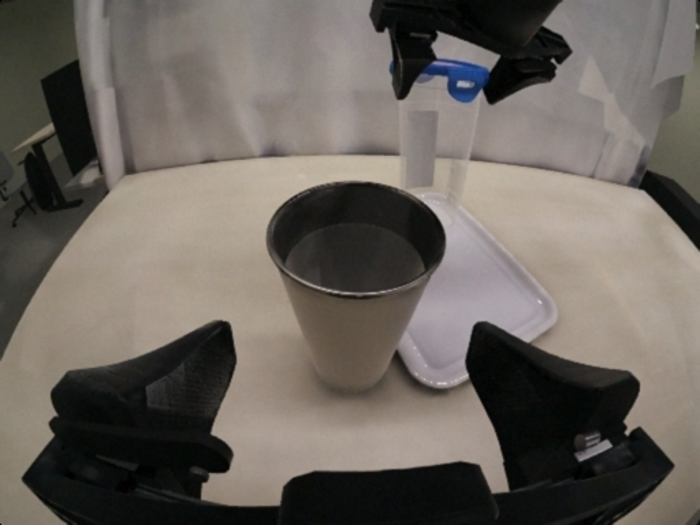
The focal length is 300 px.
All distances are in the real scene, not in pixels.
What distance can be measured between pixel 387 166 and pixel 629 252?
47.4 centimetres

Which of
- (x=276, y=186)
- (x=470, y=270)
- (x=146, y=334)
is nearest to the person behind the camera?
(x=146, y=334)

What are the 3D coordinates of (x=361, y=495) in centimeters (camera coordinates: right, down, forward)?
(0.1, 2.1, 2.1)

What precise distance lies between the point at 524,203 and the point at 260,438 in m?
0.500

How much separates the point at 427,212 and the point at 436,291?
0.163 m

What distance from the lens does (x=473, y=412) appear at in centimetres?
21.4

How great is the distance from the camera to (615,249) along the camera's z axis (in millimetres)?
370

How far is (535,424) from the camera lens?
0.220 ft

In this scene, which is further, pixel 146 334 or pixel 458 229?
pixel 458 229

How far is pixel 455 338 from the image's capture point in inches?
10.39

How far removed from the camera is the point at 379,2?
0.127 m

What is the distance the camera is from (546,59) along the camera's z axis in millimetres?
165

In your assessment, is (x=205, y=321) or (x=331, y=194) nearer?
(x=331, y=194)

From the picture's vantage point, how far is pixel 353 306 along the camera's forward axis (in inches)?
4.92

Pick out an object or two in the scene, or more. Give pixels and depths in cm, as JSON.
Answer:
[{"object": "silver metal cup", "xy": [345, 304], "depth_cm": 12.4}, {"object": "blue lid", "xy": [481, 75], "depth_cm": 19.4}]

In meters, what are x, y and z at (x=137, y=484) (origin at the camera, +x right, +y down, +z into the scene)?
(-0.050, 0.053, 0.044)

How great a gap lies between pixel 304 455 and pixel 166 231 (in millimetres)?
348

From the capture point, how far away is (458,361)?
0.246 meters
